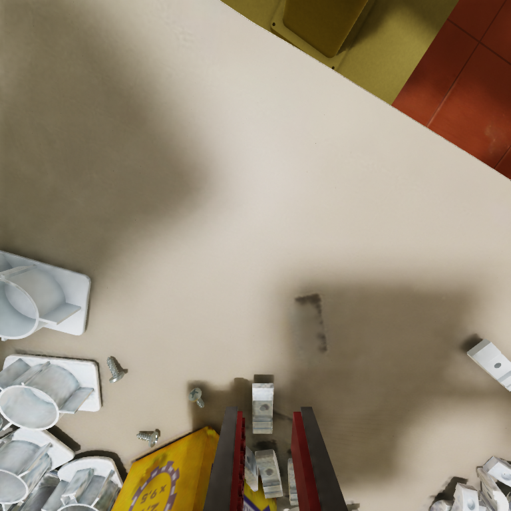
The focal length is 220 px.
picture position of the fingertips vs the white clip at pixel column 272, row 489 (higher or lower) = higher
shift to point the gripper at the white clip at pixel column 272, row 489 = right by 0.4 centimetres, then down by 5.6 centimetres
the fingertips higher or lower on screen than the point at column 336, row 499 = higher
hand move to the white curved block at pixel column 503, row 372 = right by 10.4 centimetres, then up by 1.8 centimetres, then forward by 1.4 centimetres
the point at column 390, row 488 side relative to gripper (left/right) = right
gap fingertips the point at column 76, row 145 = 13.0 centimetres
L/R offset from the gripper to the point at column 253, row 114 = left by 0.6 centimetres
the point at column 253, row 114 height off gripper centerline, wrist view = up by 11.9 centimetres
